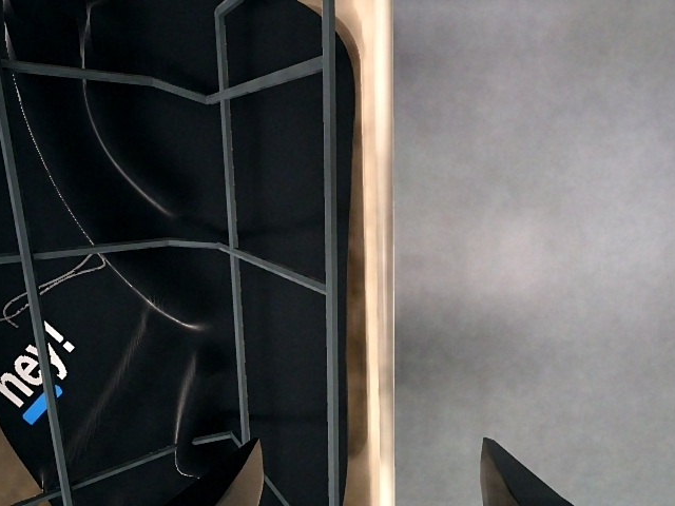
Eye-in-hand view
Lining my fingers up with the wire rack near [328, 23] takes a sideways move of 0.012 meters left.
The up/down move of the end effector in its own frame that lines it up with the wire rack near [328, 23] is 0.088 meters up.
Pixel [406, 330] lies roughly 0.252 meters from the fingertips.
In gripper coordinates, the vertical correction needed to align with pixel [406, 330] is 0.078 meters down.
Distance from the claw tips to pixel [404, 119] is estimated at 0.248 meters.
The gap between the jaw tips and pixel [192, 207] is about 0.166 meters.
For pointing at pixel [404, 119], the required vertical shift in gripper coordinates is up.
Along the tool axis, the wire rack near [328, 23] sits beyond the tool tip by 0.056 meters.
